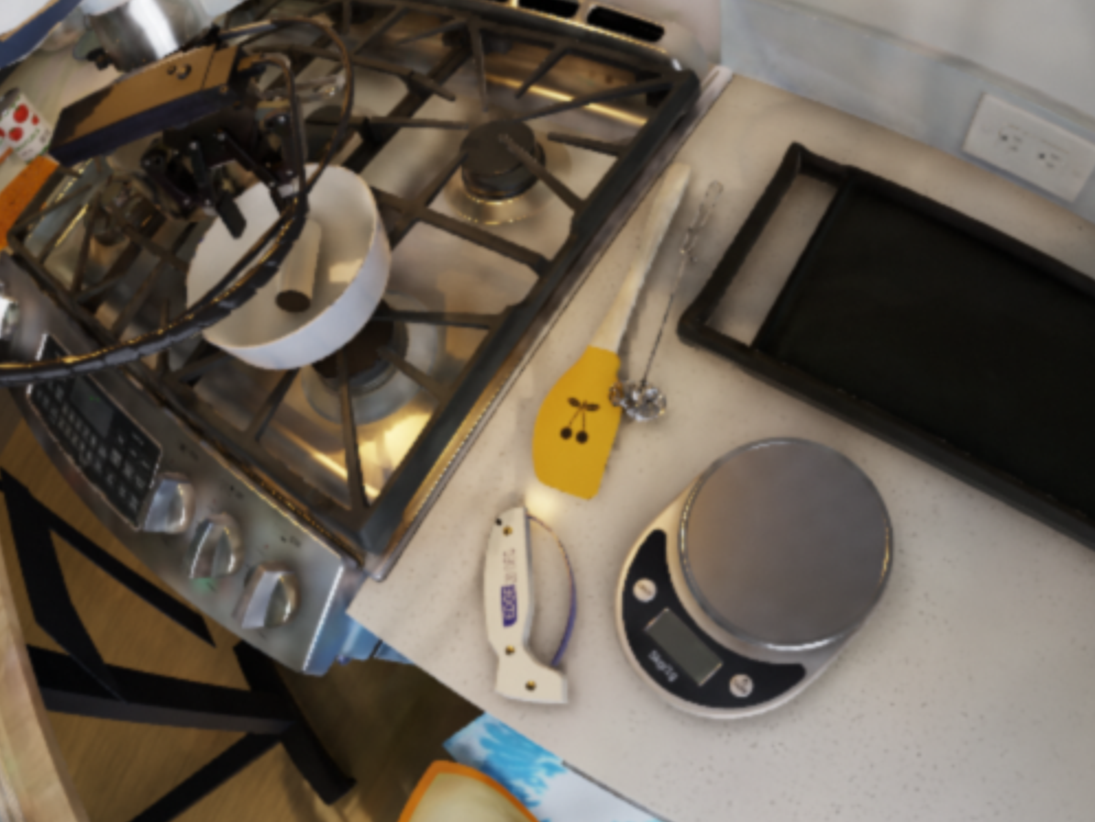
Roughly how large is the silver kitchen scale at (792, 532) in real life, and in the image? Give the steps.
Real span ≈ 20.2 cm
Edge pixels: (646, 685), (861, 470)
Span in the image = √((861 - 646)² + (685 - 470)²) = 304 px
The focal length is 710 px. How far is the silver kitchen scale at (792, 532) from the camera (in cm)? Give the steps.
Depth = focal length × real span / span in the image = 710 × 20.2 / 304 = 47.2 cm
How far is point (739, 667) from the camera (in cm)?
43.3
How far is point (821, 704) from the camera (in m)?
0.438
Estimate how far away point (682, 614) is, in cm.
45.1
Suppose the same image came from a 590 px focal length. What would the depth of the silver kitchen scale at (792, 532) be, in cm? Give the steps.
Depth = focal length × real span / span in the image = 590 × 20.2 / 304 = 39.2 cm
